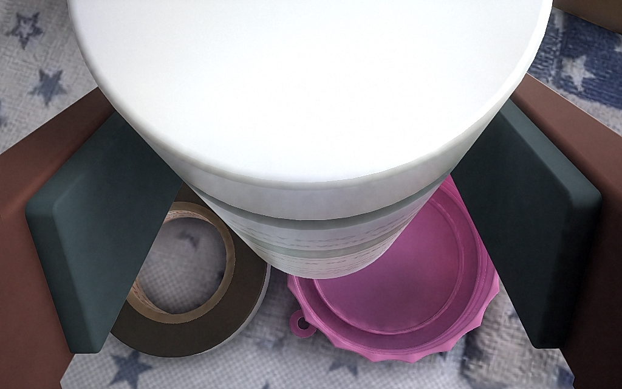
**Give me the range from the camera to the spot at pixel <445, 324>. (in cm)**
18.0

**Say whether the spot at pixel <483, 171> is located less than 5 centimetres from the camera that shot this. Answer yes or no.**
No.

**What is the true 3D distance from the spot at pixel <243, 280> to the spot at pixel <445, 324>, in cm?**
7.0

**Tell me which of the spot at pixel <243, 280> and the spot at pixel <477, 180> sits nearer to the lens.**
spot at pixel <477, 180>

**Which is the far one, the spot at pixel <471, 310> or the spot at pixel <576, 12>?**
spot at pixel <576, 12>

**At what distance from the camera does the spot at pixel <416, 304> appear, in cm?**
18.2

